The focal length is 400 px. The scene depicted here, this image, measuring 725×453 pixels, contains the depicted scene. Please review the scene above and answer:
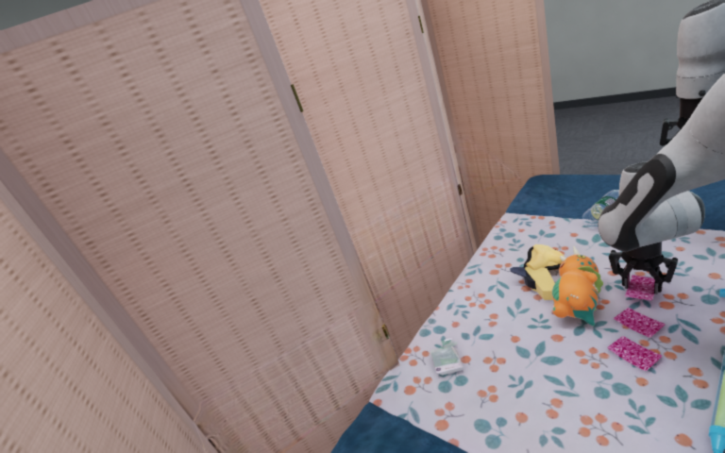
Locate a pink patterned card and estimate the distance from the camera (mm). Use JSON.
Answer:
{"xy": [643, 287], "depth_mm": 1014}

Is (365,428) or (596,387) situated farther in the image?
(365,428)

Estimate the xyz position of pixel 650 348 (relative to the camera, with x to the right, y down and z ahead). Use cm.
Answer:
(64.3, 27.2, 89.4)

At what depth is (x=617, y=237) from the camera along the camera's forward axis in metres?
0.80

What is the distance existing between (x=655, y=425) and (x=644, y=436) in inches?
1.35

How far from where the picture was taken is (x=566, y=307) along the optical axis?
98.7 cm

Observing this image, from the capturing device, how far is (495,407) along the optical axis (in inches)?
35.14

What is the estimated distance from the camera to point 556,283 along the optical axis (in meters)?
1.03

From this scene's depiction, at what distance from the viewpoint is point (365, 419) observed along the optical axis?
971 millimetres

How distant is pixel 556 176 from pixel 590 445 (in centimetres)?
115.6

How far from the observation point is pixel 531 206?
5.020 feet

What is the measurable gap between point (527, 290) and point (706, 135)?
662 millimetres

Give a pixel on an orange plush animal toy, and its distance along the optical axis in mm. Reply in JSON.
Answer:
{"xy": [579, 290], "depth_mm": 972}

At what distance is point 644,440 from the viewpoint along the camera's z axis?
2.448 feet

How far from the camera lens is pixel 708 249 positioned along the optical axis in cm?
108.0

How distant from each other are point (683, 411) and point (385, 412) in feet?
1.97

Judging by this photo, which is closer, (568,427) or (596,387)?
(568,427)

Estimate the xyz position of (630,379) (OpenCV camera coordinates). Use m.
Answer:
(0.567, 0.325, 0.850)
